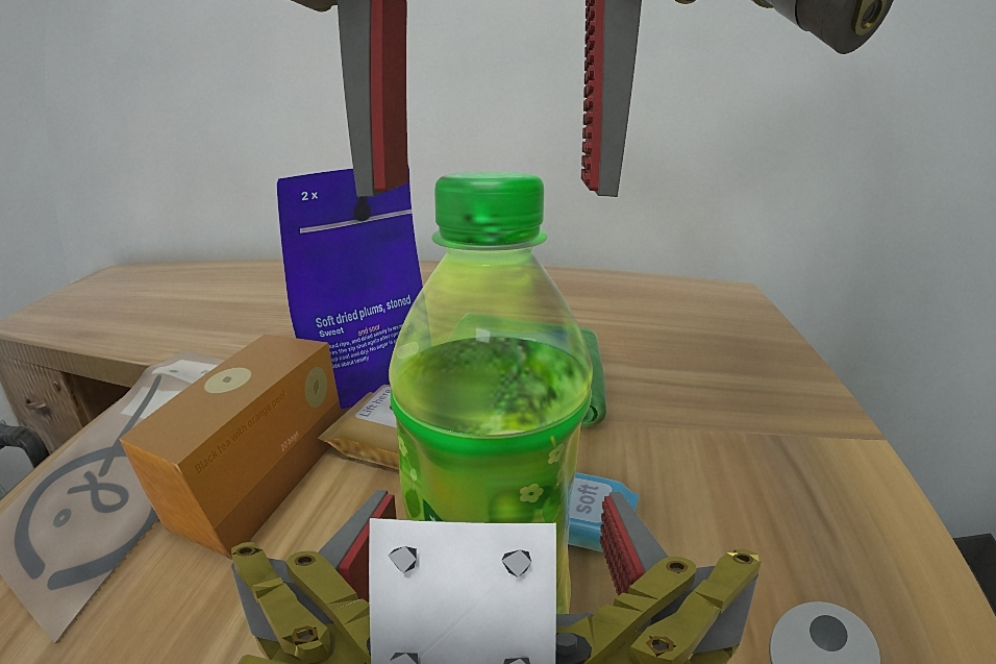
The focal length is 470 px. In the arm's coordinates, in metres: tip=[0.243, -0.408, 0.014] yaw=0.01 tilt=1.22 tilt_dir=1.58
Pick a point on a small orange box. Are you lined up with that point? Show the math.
Small orange box: at (212, 468)
Spot straight below the gripper: (500, 592)
Offset right in the image ≈ -0.155 m
Offset up in the image ≈ 0.021 m
Image right, in the arm's axes = (cos(yaw), sin(yaw)) = (cos(0.01), sin(0.01)) = (1.000, 0.010)
Image up, in the arm's axes = (-sin(yaw), cos(yaw)) = (-0.010, 1.000)
Move = offset right * image right + offset up * image up = -0.155 * (1.000, 0.010) + 0.021 * (-0.010, 1.000) = (-0.155, 0.019) m
New position = tip + move = (0.243, -0.408) + (-0.155, 0.019) = (0.088, -0.389) m
Distance to move = sqrt((-0.155)^2 + 0.019^2) = 0.156 m
Lined up (within 0.02 m)? 0.156 >= 0.02, so no
